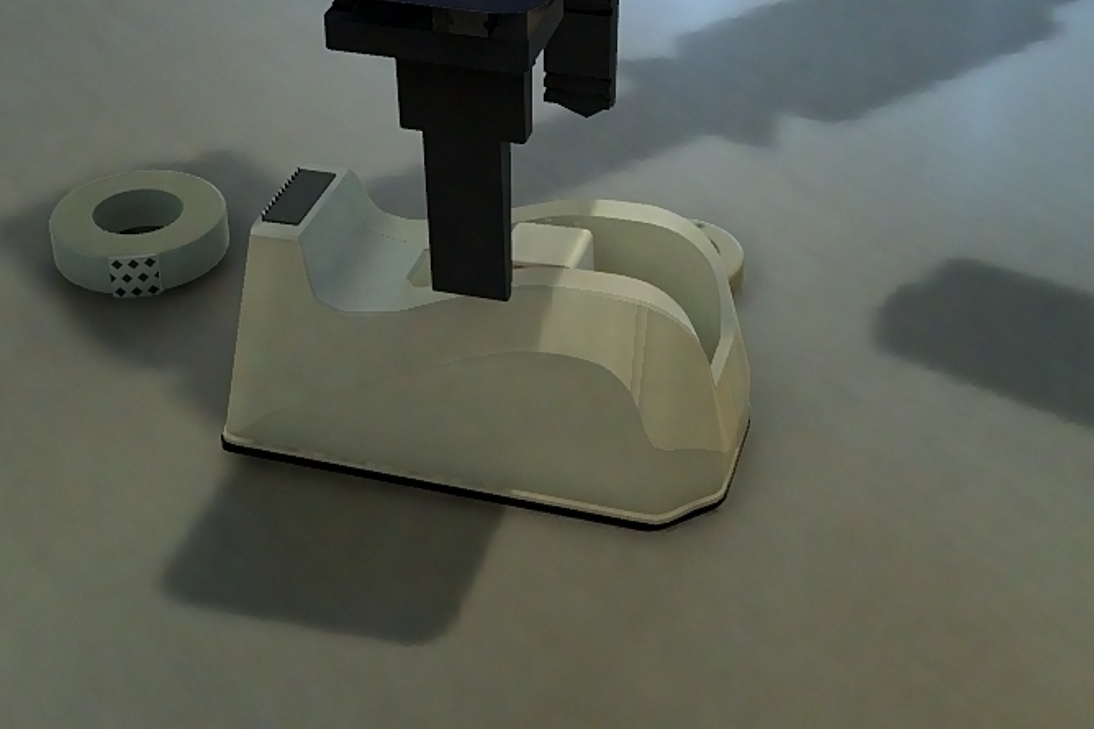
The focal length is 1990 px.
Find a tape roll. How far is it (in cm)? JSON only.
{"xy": [185, 246], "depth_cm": 52.0}
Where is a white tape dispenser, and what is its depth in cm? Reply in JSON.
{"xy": [352, 356], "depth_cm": 44.2}
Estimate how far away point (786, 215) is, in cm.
55.7
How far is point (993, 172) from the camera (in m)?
0.578
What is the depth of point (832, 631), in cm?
41.0
